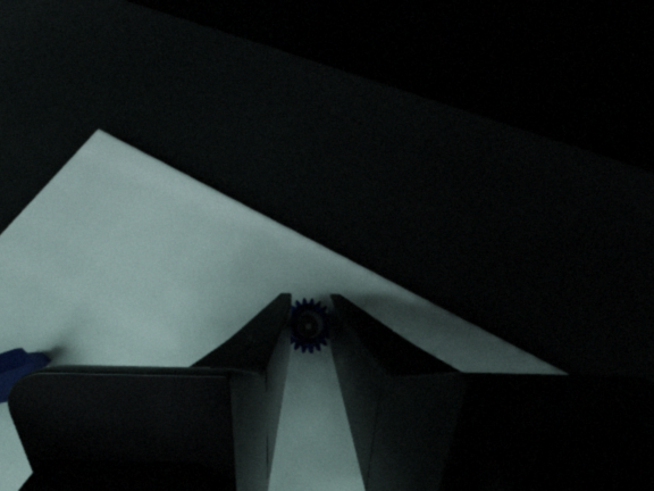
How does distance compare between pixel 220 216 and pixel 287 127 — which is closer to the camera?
pixel 220 216

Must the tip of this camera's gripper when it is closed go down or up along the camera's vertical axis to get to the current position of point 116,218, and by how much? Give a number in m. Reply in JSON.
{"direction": "up", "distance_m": 0.037}

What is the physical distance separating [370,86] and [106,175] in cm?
16.2

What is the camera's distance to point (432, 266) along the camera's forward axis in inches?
5.90

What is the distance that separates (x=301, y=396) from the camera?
0.118 m

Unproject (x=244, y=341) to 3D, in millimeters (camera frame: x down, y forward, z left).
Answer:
(23, 65, 20)

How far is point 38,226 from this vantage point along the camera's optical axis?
123 mm

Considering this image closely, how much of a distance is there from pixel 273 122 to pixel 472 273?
136 mm

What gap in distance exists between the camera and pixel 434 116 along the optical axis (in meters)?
0.180

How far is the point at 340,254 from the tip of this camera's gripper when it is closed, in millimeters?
43

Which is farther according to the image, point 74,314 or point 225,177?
point 225,177

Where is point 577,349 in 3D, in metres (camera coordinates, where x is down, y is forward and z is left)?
(0.047, 0.146, -0.112)

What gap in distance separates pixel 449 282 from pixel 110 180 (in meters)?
0.181

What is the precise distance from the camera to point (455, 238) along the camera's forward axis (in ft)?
0.513

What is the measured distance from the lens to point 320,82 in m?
0.178

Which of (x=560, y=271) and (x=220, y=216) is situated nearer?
(x=220, y=216)

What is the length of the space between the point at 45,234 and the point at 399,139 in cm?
19.4

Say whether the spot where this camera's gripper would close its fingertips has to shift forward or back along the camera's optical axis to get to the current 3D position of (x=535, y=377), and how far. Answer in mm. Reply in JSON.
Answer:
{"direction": "back", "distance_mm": 71}

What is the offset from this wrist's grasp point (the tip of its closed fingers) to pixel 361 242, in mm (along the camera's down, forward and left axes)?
(-25, 39, -25)

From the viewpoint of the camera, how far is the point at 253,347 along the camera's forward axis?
0.063 meters

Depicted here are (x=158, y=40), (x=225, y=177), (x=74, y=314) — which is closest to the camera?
(x=74, y=314)

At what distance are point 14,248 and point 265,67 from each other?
0.561ft

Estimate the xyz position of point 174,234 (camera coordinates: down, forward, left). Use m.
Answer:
(-0.005, 0.131, 0.076)

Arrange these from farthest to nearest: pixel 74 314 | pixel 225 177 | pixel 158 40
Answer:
pixel 158 40 > pixel 225 177 > pixel 74 314

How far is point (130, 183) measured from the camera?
0.446 ft

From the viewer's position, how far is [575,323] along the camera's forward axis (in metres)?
0.150

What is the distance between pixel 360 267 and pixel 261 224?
5.3 cm
